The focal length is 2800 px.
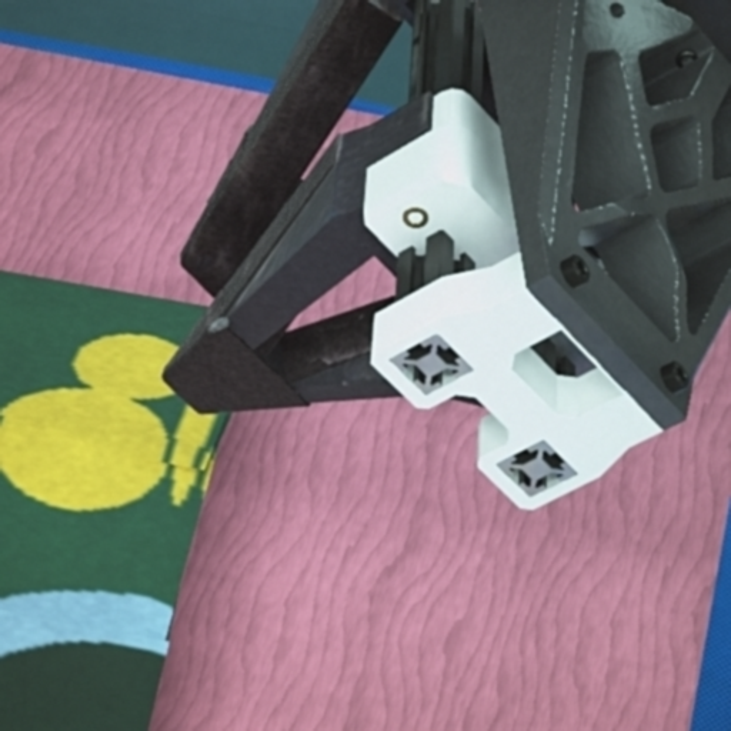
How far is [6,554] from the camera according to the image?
2.201 ft

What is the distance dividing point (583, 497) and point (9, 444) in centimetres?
15.2

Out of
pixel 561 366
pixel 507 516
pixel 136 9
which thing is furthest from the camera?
pixel 136 9

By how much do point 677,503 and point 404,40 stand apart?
1.063 ft

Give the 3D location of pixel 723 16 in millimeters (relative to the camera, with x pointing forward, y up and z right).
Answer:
(489, 61, 62)

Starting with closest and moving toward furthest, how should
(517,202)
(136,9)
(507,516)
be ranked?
(517,202)
(507,516)
(136,9)

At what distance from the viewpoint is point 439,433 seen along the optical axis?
0.75m

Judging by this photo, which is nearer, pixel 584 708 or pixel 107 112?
pixel 584 708

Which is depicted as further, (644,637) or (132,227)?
(132,227)

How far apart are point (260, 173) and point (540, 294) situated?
121 mm

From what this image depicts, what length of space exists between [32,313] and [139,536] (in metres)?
0.09

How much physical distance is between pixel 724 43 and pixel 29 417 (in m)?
0.27

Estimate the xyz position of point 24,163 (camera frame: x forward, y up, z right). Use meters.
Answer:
(0.825, 0.059, -0.100)

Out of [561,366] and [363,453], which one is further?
[363,453]

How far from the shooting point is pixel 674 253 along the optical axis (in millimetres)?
478

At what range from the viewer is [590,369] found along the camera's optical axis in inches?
19.74

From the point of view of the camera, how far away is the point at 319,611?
70.1 centimetres

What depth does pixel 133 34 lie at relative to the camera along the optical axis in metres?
1.02

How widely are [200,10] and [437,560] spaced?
0.36 meters

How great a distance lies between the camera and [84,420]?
70.7 cm

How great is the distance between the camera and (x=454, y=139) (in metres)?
0.48

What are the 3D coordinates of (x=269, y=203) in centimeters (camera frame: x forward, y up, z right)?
(56.6, 3.3, -1.9)

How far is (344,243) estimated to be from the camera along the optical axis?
19.33 inches
